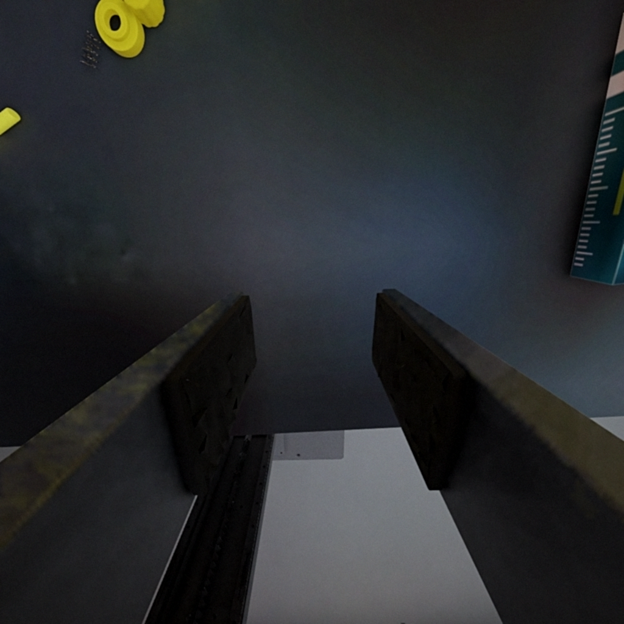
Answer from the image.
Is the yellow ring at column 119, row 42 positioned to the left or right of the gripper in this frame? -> Pretty sure it's left.
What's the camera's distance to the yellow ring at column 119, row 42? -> Somewhere near 0.139 m.
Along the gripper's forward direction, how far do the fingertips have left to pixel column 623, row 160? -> 0.098 m from the fingertips.
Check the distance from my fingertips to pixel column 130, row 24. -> Roughly 0.199 m.
